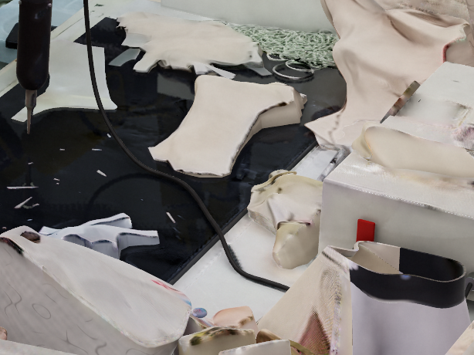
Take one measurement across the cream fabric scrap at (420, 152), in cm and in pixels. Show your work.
Real span ≈ 4.0 cm
Endpoints: (415, 170), (425, 138)
Apparent span = sqrt((425 - 415)^2 + (170 - 138)^2) = 34 px
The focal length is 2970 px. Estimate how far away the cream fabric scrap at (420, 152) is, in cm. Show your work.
Distance = focal length * real span / apparent span = 2970 * 4.0 / 34 = 349.4 cm
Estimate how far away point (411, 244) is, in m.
3.472
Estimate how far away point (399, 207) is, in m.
3.460
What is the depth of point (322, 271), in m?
3.321
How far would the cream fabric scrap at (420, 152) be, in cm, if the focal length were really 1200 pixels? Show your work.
Distance = focal length * real span / apparent span = 1200 * 4.0 / 34 = 141.2 cm
